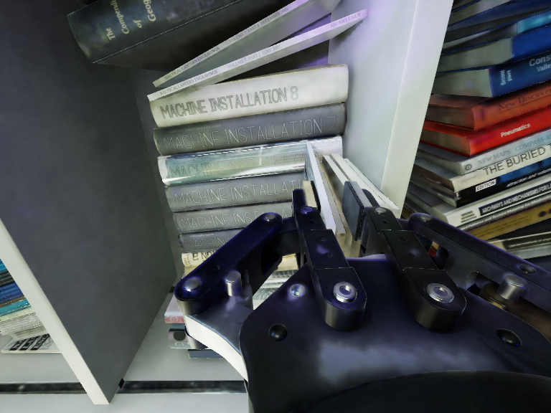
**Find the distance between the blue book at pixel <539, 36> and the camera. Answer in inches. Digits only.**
10.3

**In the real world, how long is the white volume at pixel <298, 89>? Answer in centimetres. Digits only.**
25.1

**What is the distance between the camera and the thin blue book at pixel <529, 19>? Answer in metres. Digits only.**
0.259

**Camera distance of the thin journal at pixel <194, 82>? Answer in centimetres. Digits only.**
26.8

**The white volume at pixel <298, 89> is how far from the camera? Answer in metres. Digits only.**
0.305

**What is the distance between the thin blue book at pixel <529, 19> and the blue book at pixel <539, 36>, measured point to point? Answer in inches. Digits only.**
0.8

